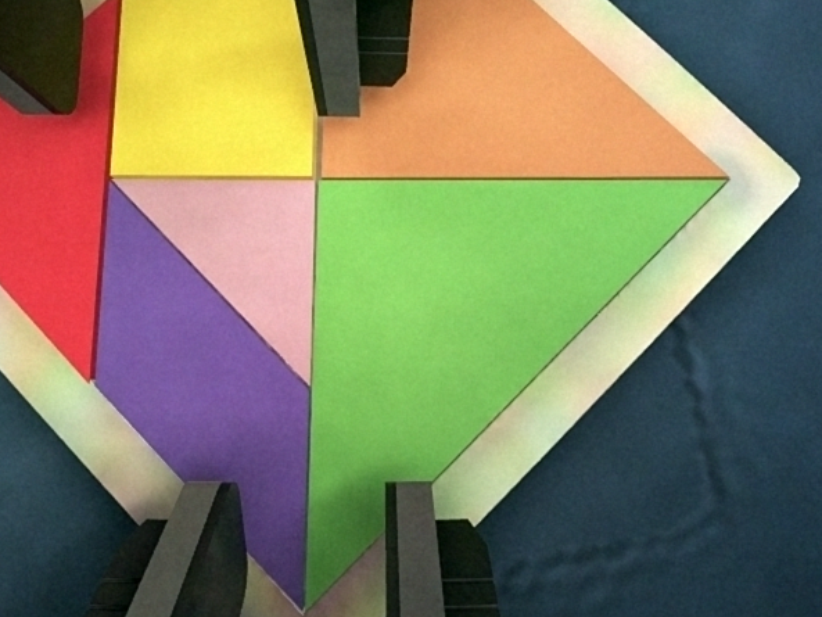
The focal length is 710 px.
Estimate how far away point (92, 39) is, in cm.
12.6
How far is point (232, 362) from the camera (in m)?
0.117
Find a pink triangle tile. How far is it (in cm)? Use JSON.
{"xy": [276, 259], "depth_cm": 12.0}
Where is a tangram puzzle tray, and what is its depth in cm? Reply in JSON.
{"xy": [477, 481], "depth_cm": 11.5}
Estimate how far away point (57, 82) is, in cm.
10.9
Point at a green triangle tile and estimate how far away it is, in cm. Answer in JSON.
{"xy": [433, 271], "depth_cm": 12.0}
